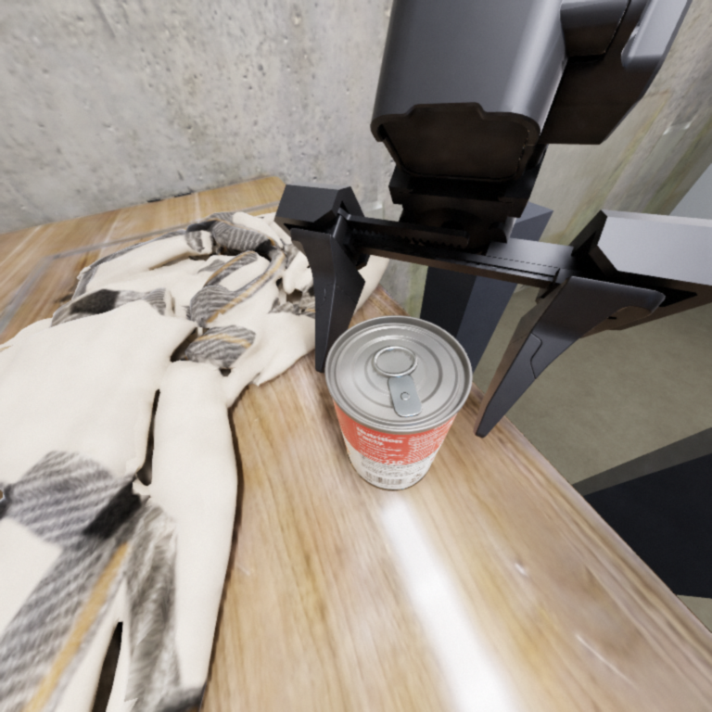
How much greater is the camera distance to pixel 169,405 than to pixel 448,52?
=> 12.9 centimeters.
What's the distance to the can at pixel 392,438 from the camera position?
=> 10.1 centimeters.
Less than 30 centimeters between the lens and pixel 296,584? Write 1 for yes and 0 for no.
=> 1
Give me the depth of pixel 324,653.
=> 12.7 centimeters.
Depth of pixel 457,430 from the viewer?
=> 19.6 centimeters.
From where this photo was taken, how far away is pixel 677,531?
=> 32.7 centimeters.
